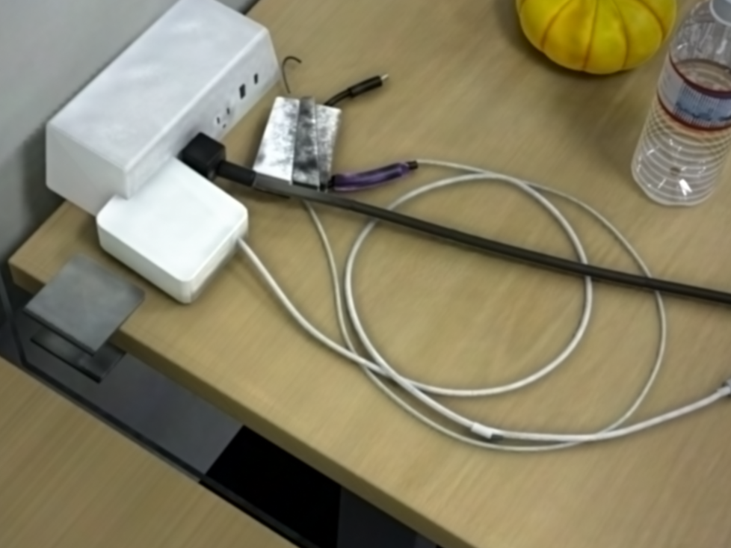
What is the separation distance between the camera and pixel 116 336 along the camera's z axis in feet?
3.130

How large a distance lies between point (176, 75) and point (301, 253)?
0.498ft

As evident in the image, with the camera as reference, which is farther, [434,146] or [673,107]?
[434,146]

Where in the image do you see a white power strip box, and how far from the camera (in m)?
(214, 88), 0.989 m

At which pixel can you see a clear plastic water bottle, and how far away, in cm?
(674,170), 98.5 cm

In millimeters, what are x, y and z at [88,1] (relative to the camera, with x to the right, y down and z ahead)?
(-195, -192, 997)

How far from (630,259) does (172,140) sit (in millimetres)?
331

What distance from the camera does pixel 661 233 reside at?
100.8cm

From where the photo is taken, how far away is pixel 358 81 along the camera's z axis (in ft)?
3.526

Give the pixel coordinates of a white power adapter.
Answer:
(193,211)

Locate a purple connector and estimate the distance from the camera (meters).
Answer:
(403,169), 1.020 meters

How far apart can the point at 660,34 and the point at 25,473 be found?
0.562m

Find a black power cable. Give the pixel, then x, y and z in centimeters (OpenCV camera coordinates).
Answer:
(207, 154), at (-11.0, -8.3, 97.9)

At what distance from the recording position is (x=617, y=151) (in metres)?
1.048

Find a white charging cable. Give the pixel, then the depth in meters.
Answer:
(365, 369), 0.930 meters

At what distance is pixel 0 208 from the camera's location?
1.027 m

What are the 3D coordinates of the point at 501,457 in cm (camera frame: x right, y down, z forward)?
(8.7, 11.8, 90.2)

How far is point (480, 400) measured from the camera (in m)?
0.925

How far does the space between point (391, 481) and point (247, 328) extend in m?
0.146

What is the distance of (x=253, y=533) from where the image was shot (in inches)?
34.07

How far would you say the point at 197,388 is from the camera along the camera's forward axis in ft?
3.078

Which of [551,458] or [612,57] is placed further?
[612,57]

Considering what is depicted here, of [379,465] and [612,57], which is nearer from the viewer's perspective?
[379,465]
